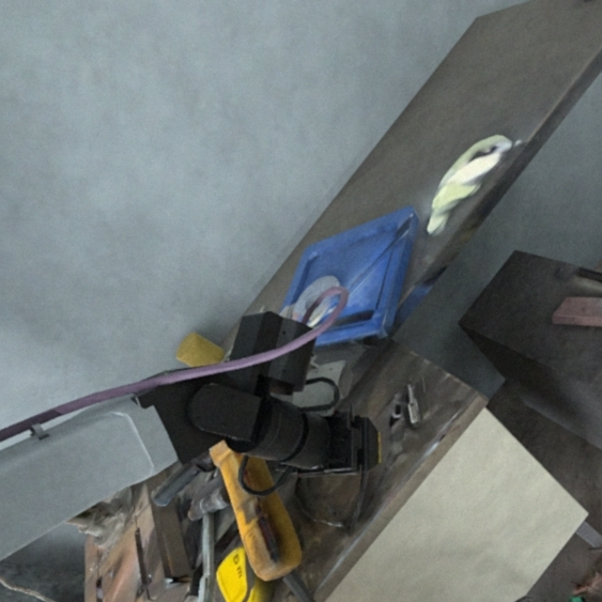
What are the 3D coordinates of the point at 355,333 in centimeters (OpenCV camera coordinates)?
(8.4, 5.3, 60.6)

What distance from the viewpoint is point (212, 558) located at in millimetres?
569

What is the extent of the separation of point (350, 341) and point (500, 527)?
1.397 ft

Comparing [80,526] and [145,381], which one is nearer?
[145,381]

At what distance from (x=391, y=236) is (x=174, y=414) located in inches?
19.92

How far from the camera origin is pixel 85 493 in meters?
0.267

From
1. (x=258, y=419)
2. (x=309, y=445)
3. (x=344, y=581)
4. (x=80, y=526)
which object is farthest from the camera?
(x=80, y=526)

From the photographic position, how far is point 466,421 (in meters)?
0.499

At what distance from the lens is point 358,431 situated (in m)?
0.423

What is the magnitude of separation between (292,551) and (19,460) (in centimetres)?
35.4

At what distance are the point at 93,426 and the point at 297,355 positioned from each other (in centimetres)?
17.0

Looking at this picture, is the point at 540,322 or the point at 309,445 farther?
the point at 540,322

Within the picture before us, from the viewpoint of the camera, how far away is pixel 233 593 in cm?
51.2

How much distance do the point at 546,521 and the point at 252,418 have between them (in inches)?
28.05

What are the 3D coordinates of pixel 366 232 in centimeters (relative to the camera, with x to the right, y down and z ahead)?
(12.1, -11.1, 74.8)

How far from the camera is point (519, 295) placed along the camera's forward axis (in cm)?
96.5

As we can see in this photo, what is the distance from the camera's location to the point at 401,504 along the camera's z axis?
495 millimetres

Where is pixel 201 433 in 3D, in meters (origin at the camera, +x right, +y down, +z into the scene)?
(-0.071, 0.101, 0.311)

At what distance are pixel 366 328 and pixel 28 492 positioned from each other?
16.95 inches

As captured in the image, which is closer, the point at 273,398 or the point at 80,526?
the point at 273,398

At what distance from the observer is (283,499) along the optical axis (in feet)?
1.986

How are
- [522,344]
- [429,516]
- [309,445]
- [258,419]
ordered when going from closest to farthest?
[258,419] < [309,445] < [429,516] < [522,344]

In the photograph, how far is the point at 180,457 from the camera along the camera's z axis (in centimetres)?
29.8
